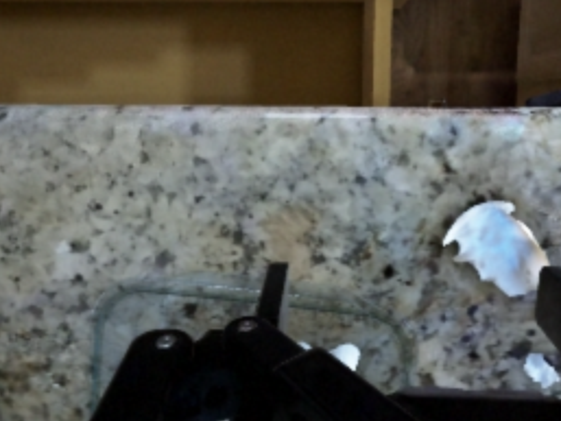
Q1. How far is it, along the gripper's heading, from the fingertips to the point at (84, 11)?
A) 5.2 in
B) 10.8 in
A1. B

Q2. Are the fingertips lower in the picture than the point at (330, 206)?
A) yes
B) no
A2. A

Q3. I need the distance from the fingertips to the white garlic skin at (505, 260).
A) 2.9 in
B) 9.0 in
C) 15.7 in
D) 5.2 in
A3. D

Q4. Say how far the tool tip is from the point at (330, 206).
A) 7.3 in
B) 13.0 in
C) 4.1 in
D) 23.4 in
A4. C

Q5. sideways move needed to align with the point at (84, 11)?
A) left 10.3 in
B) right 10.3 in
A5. A

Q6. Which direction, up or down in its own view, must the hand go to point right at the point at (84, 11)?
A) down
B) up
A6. B

